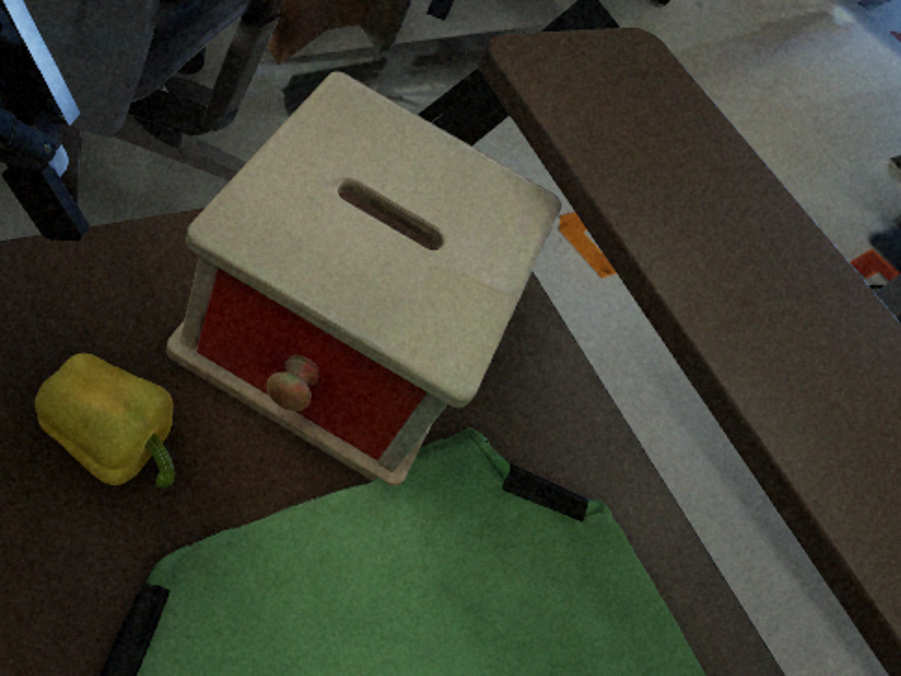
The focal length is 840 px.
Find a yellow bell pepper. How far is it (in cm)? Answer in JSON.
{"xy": [104, 438], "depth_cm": 38.1}
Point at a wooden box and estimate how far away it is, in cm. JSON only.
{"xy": [362, 267], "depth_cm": 39.5}
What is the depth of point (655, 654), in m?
0.438
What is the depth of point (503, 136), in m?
1.775
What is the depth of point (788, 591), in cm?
131.6
